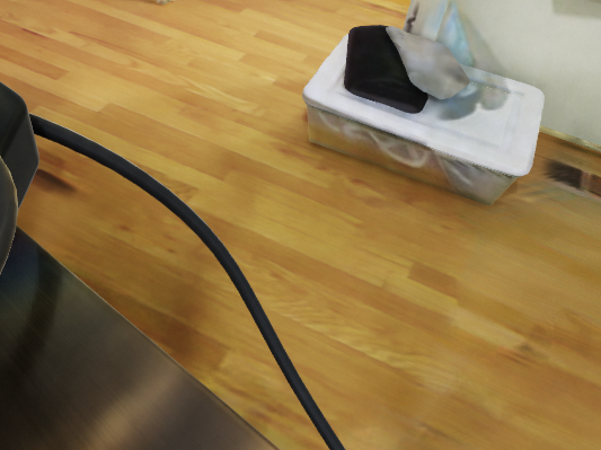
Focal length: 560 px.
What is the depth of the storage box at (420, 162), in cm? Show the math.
Physical span ≈ 50.7 cm
Endpoints: (307, 123), (505, 191)
Span in pixels = √((505 - 307)² + (191 - 123)²) = 209 px
Distance = focal length · physical span / span in pixels = 560 · 50.7 / 209 = 135.8 cm
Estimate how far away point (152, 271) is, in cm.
115.3
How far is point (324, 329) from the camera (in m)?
1.10
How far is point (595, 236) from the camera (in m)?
1.36
